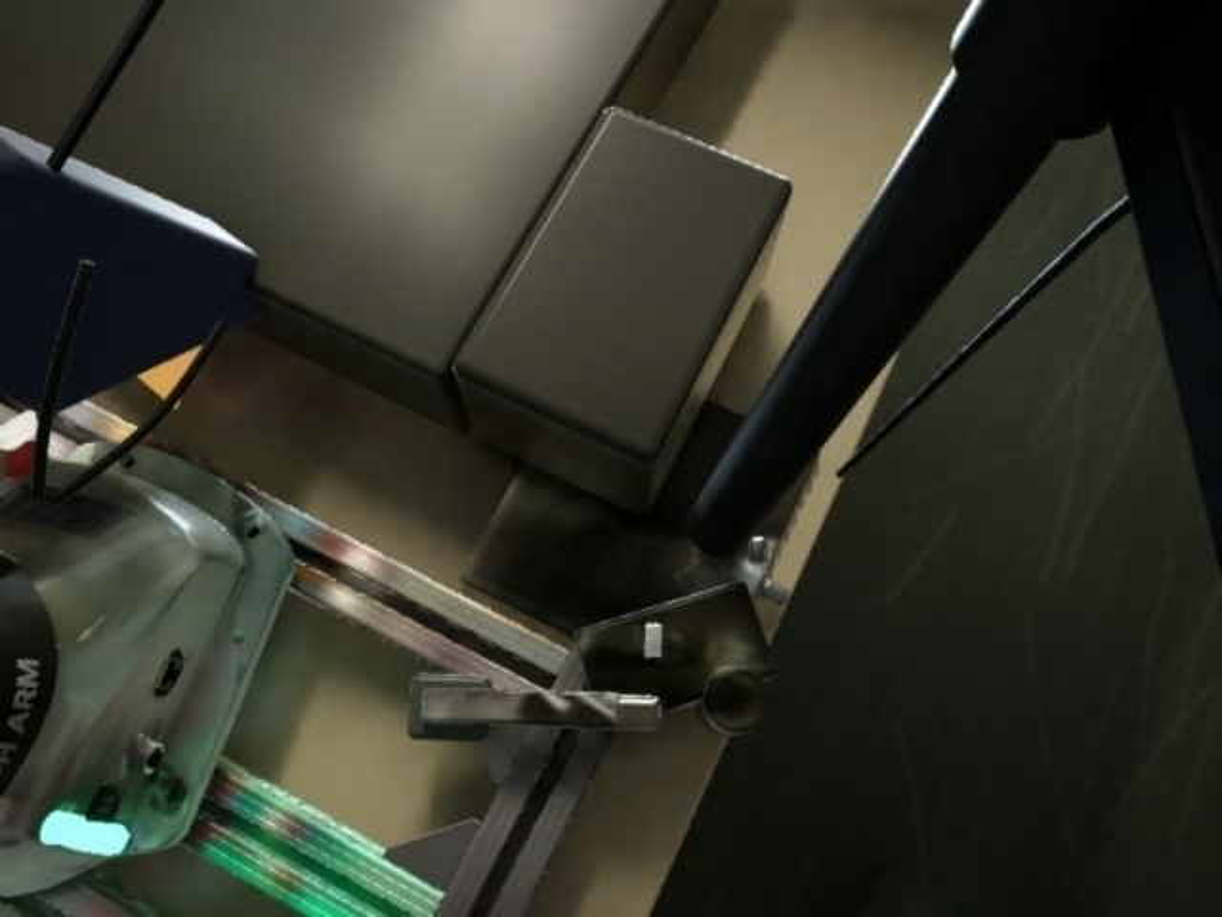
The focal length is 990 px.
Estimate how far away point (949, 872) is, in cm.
138.6
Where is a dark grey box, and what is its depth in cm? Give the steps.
Position in the image: (634, 291)
Edges: (536, 466), (698, 141)
Apparent size = √((698 − 536)² + (466 − 141)²) = 363 px
Real size ≈ 19.3 cm
Distance from the camera = focal length × real size ÷ apparent size = 990 × 19.3 ÷ 363 = 52.6 cm
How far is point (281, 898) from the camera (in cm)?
47.0
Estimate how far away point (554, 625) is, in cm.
54.2
